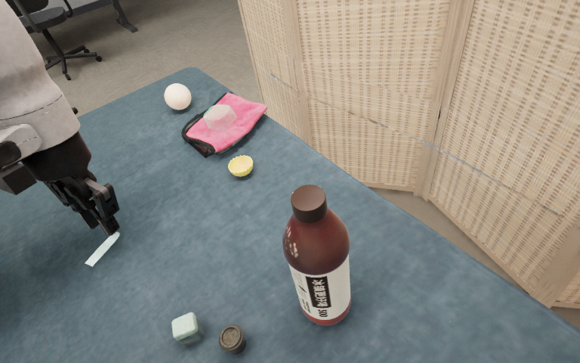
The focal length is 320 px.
the depth at the brown bottle at [319, 242]? -> Approx. 27.7 centimeters
the depth at the yellow fluted cup at [238, 168]? -> Approx. 61.2 centimeters
the depth at the clear container at [220, 116]? -> Approx. 64.8 centimeters
the depth at pixel [251, 15]? -> Approx. 132.0 centimeters
the depth at the light pink ball at [177, 100]? -> Approx. 76.3 centimeters
the depth at pixel [300, 10]? -> Approx. 99.0 centimeters
